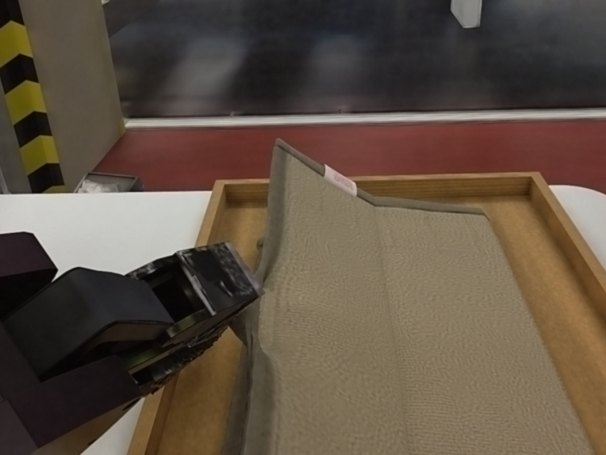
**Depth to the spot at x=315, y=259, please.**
around 36.5 centimetres

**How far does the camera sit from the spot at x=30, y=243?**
around 17.7 centimetres

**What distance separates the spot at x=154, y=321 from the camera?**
around 19.9 centimetres

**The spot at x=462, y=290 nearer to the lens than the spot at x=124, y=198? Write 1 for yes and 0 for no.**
1

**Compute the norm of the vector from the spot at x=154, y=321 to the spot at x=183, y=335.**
around 2.5 centimetres

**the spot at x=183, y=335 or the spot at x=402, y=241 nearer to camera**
the spot at x=183, y=335

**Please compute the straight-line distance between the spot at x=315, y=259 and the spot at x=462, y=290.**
around 9.4 centimetres

